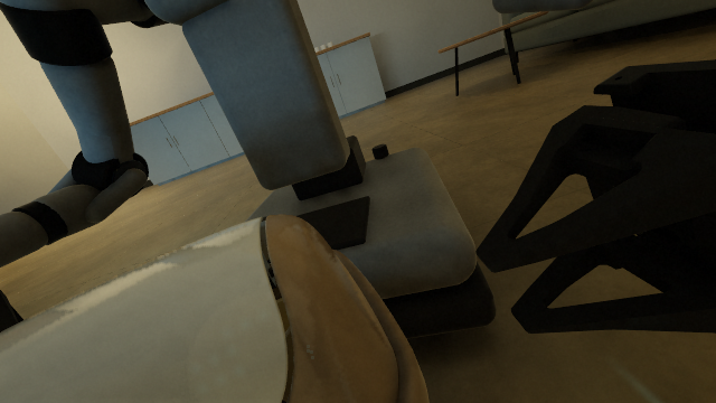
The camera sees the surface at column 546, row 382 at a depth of 0.331m.
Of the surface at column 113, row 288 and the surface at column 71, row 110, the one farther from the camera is the surface at column 71, row 110.
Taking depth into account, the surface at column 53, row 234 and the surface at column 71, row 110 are 0.182m apart.
